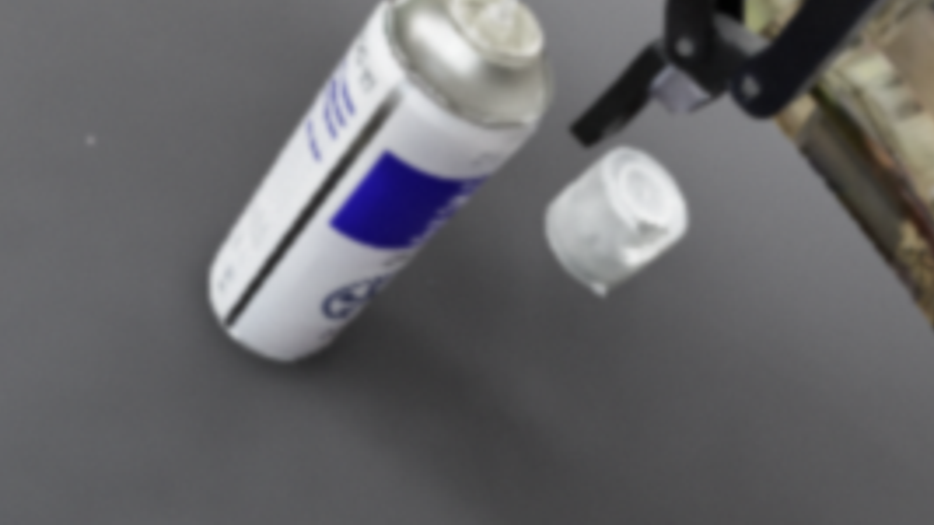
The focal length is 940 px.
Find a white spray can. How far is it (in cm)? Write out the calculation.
Pixel: (376, 180)
Opposite edges: (311, 107), (436, 228)
Span in the image = √((436 − 311)² + (228 − 107)²) = 174 px
Physical span ≈ 5.6 cm
Depth = focal length × physical span / span in the image = 940 × 5.6 / 174 = 30.3 cm
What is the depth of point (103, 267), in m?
0.371
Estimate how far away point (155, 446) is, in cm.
34.9
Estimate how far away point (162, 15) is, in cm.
44.5
